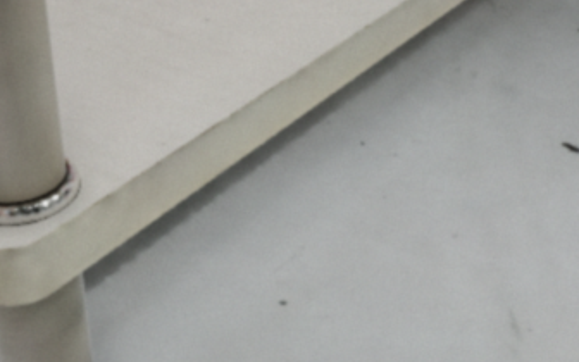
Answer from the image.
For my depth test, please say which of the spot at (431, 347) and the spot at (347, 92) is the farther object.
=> That would be the spot at (347, 92).
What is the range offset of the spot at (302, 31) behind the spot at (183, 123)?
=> The spot at (302, 31) is 4.8 cm farther back.
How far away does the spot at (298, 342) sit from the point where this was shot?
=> 26.3 cm.
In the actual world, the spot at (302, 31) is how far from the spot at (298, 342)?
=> Just about 9.5 cm.
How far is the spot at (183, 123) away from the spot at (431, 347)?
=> Straight line: 9.7 cm.
